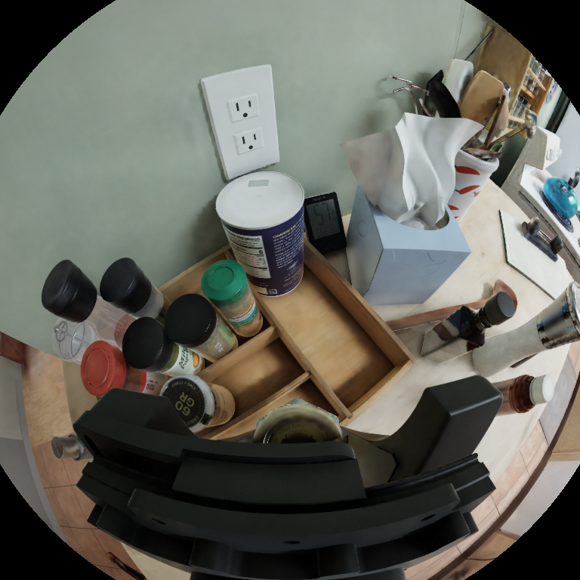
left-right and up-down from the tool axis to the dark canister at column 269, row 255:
Left 1.0 in, up 3.9 in
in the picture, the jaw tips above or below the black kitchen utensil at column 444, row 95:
Below
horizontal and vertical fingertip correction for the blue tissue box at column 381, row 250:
Right 3.2 in, up 4.3 in
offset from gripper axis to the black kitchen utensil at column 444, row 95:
Right 6.8 in, up 11.9 in
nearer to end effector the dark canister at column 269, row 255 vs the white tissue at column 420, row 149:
The dark canister
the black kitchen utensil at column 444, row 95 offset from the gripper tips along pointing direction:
4.3 in
